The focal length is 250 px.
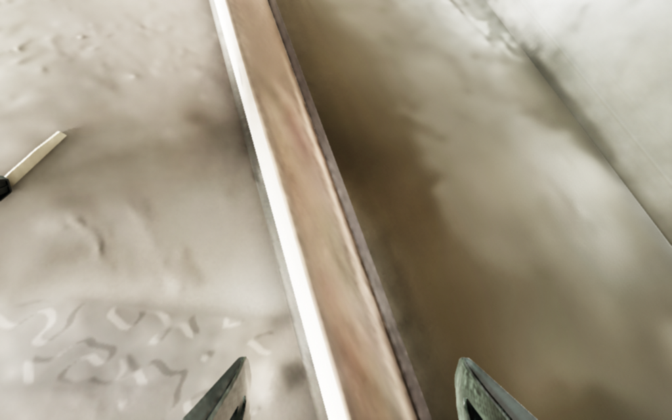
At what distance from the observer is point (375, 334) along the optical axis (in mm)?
138

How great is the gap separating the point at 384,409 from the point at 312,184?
5.01 inches

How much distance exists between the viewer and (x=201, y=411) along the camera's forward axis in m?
0.072

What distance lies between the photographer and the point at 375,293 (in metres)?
0.149

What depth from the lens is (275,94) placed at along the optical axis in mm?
184

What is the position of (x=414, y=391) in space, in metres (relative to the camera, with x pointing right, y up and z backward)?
(0.041, -0.096, -0.134)

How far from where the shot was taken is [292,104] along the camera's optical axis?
184 mm

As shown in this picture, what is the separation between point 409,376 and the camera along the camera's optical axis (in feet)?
0.448

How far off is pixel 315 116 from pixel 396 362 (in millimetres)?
166

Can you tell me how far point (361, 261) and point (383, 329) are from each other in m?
0.038

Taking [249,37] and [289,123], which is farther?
[249,37]

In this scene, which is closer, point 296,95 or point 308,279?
point 308,279

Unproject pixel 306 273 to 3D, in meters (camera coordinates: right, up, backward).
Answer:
(-0.017, -0.036, -0.142)

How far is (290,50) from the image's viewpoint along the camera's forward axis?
0.207 meters

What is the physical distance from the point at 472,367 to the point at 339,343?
0.063m

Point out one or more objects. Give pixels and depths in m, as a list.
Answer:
- long reddish-brown board [352, 344]: 0.133 m

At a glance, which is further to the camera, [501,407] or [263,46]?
[263,46]

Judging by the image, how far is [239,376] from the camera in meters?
0.088
